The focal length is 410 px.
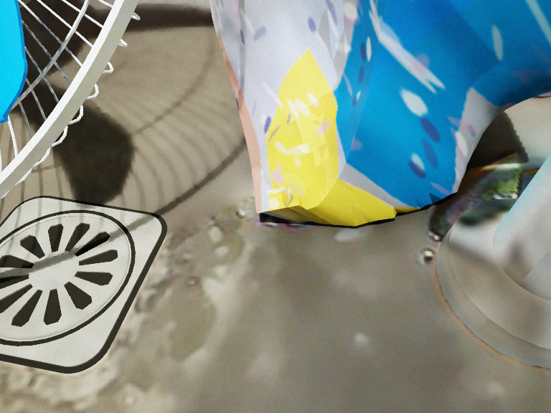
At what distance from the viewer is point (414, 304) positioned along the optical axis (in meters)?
0.189

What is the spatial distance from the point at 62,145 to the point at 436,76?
0.224m

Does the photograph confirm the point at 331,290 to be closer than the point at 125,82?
Yes

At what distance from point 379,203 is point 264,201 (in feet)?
0.196

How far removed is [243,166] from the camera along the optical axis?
0.251 m

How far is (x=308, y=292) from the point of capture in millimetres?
195

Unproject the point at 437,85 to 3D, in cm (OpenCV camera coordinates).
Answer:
(7.2, -5.4, 17.6)

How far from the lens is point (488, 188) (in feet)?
0.769

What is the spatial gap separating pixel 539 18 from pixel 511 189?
10.9 centimetres

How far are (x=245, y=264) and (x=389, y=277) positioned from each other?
72 millimetres

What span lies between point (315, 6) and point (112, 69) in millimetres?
92

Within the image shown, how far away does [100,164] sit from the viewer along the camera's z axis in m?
0.256

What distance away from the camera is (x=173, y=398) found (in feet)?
0.549

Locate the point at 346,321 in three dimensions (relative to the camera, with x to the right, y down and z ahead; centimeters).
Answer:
(3.3, 5.3, 18.5)

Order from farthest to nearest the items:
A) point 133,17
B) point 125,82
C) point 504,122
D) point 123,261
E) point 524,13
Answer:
point 125,82 > point 504,122 > point 123,261 > point 133,17 > point 524,13

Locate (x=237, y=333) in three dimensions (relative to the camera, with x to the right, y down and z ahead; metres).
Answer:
(-0.017, 0.057, 0.183)

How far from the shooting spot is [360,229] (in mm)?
218

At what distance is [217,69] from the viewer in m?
0.321

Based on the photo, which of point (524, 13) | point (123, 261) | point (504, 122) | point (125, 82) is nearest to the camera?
point (524, 13)

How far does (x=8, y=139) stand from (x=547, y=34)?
0.302 m

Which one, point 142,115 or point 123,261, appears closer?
point 123,261

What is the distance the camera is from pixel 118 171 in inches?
9.91

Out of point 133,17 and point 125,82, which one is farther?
point 125,82
